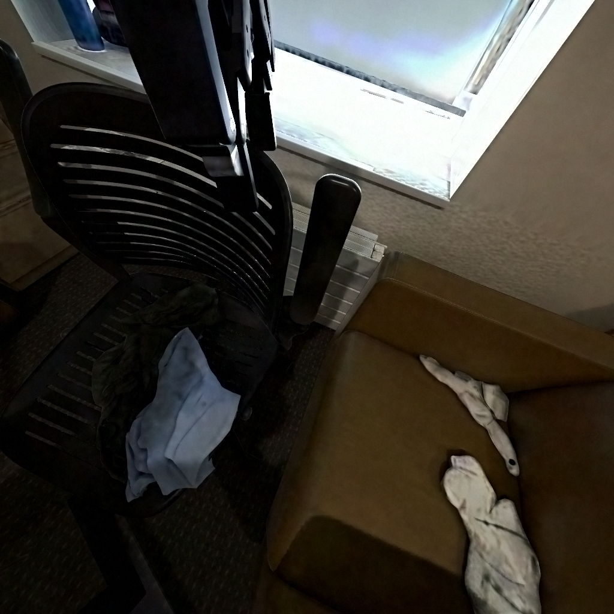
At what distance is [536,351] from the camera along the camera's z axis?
20.15 inches

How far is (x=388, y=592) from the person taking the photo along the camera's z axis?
0.421 metres

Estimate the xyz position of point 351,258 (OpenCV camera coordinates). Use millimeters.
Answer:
(131, -145, 671)

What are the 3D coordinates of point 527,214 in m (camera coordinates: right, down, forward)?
(0.535, -0.225, 0.547)

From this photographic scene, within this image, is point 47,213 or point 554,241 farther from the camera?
point 554,241

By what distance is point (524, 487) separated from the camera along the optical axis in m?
0.530

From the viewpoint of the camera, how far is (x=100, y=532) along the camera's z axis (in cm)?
63.6

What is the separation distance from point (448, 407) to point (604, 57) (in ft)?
2.377

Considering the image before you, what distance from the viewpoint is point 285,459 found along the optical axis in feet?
2.845

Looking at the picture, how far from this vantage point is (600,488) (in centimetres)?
42.1

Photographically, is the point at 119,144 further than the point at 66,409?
No

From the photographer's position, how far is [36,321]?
97.5 cm

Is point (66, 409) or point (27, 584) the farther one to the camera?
point (27, 584)

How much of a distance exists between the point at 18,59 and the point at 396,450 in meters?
0.963

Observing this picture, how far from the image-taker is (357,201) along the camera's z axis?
0.842ft

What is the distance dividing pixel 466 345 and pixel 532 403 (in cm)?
23.4

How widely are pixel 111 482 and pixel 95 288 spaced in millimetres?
1040
